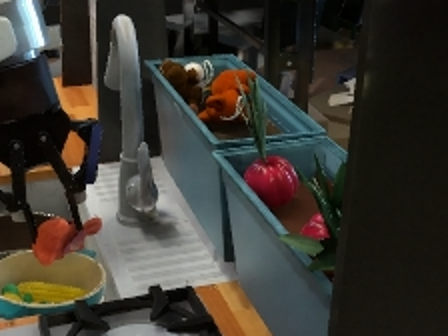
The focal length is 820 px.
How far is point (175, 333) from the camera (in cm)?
66.5
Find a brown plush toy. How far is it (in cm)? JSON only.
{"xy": [191, 83], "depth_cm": 85.6}
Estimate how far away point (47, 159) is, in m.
0.773
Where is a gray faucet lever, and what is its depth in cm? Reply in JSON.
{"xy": [145, 197], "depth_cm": 84.2}
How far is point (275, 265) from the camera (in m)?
0.575
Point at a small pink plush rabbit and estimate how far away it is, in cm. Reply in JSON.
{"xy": [51, 247], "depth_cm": 78.6}
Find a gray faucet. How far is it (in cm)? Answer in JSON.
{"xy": [123, 55], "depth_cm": 84.1}
